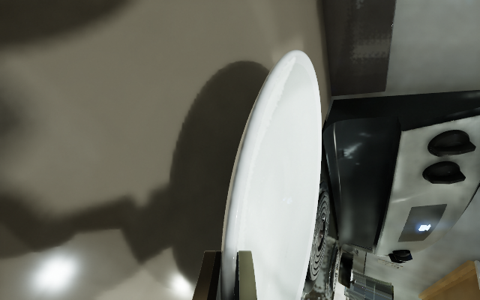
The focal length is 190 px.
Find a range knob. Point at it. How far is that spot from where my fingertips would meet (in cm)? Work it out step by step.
Where the fingertips would meet: pixel (229, 271), depth ≈ 7.9 cm
Range knob: pixel (441, 176), depth ≈ 36.1 cm
Forward = object depth − fingertip depth = 36.1 − 7.9 = 28.2 cm
Right of the fingertips ≈ 38.2 cm
Down from the fingertips ≈ 0.0 cm
Straight-line distance = √(forward² + right² + down²) = √(28.2² + 38.2² + 0.0²) = 47.5 cm
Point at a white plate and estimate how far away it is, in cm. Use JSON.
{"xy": [272, 179], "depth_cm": 14.6}
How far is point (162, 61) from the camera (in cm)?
9.5
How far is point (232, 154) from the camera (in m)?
0.15
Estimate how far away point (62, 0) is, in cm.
6.4
